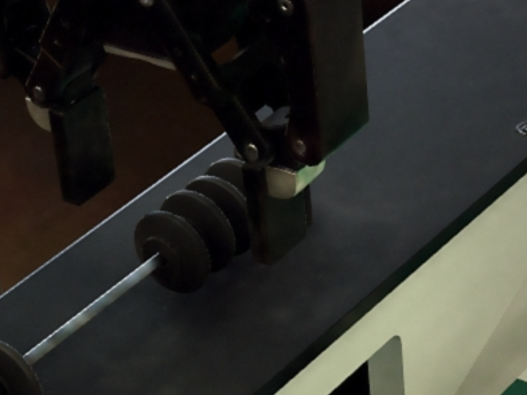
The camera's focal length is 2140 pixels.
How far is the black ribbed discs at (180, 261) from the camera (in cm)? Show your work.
Physical span ≈ 3.1 cm
Edge pixels: (139, 220), (204, 284)
Span in the image = sqrt((204 - 139)^2 + (284 - 220)^2) = 91 px
Distance = focal length * physical span / span in the image = 2140 * 3.1 / 91 = 72.9 cm
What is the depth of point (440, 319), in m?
0.813
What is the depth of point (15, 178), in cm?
258.9
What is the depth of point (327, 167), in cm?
81.2
